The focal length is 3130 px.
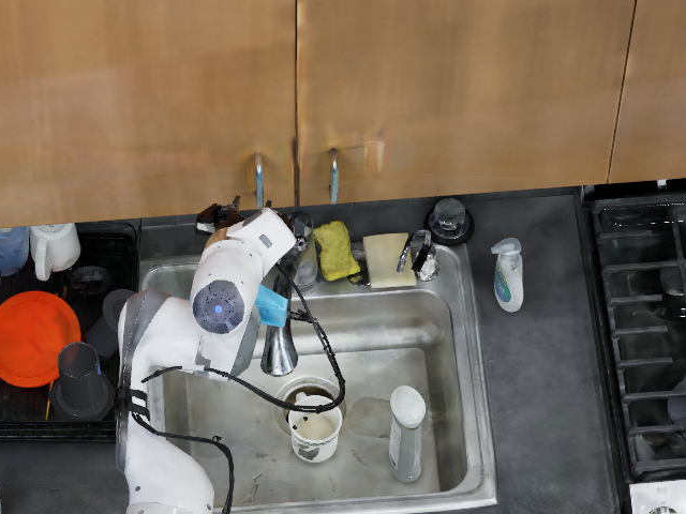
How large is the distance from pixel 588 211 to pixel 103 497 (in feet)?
2.98

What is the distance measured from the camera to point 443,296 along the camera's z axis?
5054 millimetres

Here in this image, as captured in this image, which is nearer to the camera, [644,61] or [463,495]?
[644,61]

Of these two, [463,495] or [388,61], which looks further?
[463,495]

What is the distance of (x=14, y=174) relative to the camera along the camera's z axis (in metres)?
4.40

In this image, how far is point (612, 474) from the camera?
192.72 inches

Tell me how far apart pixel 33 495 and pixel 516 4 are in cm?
122.6

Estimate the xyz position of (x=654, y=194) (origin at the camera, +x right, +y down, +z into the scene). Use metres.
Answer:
(0.502, -0.101, 5.043)

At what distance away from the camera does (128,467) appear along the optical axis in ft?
13.48

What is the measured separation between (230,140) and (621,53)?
559 millimetres

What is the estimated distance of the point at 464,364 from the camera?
4990mm

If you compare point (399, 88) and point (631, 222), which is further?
point (631, 222)

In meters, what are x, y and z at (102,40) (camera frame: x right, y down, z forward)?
(-0.319, -0.288, 4.141)

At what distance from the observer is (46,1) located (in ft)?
13.30

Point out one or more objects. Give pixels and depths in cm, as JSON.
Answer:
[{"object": "clear bottle", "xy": [405, 411], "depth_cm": 484.9}, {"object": "orange plate", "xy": [25, 341], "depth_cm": 491.5}, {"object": "dark grey hollow cylinder", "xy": [75, 386], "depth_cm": 479.6}, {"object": "sink stopper", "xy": [447, 222], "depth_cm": 507.5}, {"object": "tap spout", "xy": [281, 343], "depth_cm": 478.3}]

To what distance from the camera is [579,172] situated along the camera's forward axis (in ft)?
14.90

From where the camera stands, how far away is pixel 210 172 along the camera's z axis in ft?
14.59

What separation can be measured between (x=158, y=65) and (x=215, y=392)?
102.1 centimetres
